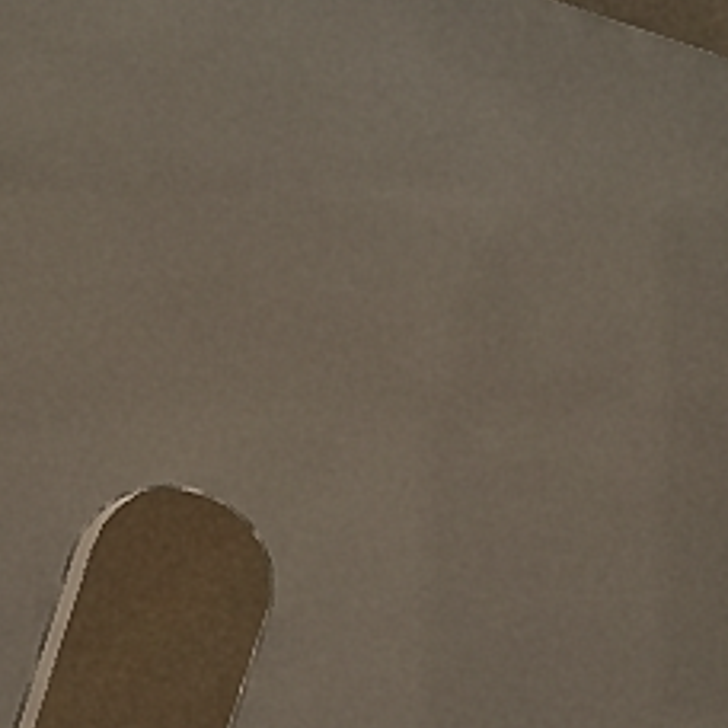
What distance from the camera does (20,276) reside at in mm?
102

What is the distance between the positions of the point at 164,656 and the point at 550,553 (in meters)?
0.11

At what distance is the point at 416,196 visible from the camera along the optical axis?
104 mm

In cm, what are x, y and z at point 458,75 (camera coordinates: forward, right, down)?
(10.5, 0.7, -2.2)

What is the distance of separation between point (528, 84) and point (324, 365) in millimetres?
27

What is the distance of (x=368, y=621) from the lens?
0.335 ft

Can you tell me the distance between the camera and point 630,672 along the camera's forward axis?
4.04 inches

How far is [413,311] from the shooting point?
4.08 inches

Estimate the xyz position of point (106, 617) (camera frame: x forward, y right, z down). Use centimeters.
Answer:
(19.9, -4.0, 4.0)

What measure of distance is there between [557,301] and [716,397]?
1.5 cm

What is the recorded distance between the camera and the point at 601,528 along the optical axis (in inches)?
4.07

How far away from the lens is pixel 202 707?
0.20m

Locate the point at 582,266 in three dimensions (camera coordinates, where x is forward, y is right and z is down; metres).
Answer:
(0.104, 0.017, -0.007)

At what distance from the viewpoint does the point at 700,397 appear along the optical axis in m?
0.10

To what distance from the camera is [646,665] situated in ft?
0.34

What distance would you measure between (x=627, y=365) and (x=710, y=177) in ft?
0.05

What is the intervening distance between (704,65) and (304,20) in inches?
1.22
